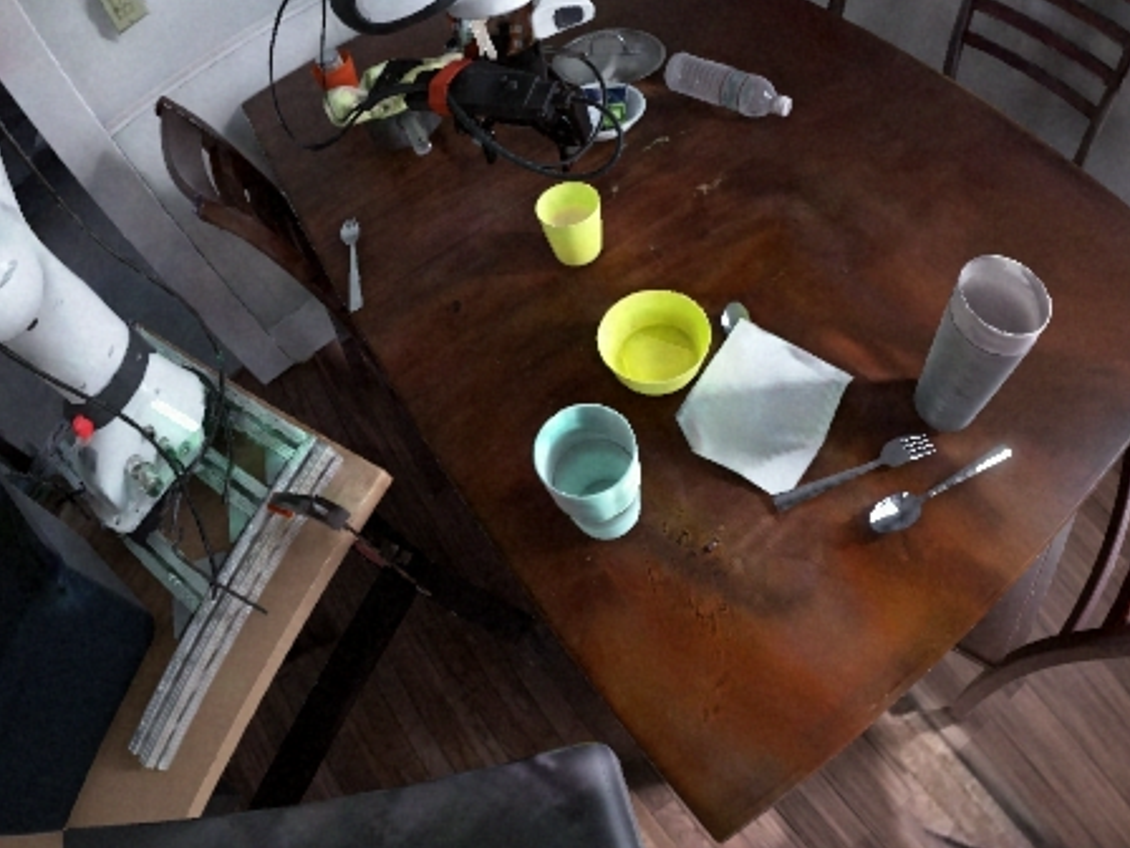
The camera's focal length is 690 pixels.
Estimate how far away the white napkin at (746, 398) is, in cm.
74.0
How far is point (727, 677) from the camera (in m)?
0.603
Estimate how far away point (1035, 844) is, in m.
1.084
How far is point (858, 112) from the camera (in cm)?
94.0
